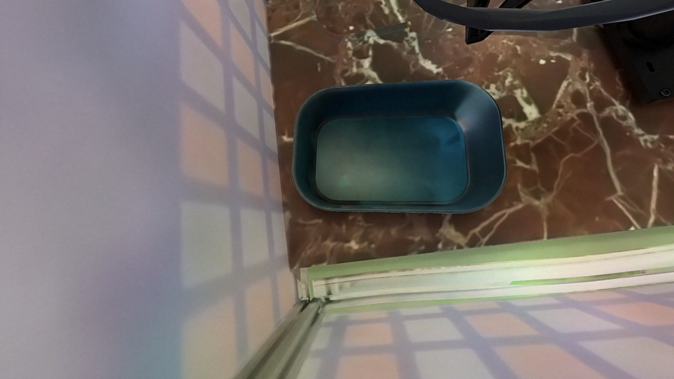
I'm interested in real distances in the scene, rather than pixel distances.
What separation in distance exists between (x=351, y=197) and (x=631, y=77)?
393 millimetres

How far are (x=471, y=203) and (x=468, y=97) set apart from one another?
0.136m

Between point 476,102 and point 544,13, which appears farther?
point 476,102

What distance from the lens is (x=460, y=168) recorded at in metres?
0.293

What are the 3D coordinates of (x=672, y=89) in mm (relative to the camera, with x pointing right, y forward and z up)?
(409, 261, 121)

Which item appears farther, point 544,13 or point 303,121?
point 303,121

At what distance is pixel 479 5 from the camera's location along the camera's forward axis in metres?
0.143

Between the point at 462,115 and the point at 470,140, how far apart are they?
0.037 metres

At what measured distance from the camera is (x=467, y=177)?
29.0cm

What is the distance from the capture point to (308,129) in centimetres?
31.0

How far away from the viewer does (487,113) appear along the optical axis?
26.3 centimetres

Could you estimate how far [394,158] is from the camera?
308 mm

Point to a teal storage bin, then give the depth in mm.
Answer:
(374,127), 319 mm

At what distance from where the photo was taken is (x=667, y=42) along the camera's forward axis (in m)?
0.268

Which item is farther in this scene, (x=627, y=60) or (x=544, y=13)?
(x=627, y=60)

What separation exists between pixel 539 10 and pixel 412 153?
0.787 feet

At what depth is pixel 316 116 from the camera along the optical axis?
0.315 metres

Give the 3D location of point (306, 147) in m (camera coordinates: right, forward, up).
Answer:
(-0.043, 0.306, 0.060)
